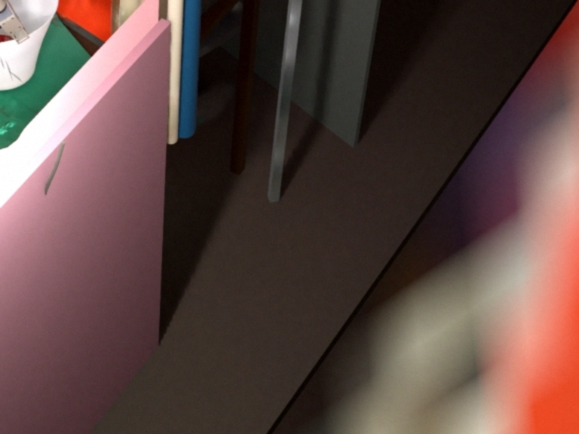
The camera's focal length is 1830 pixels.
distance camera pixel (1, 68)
The camera is 4.40 meters from pixel (1, 68).
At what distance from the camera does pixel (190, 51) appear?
Looks like 4.26 meters.
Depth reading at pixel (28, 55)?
4.40 meters.
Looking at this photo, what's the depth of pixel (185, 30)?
The depth is 4.20 meters.
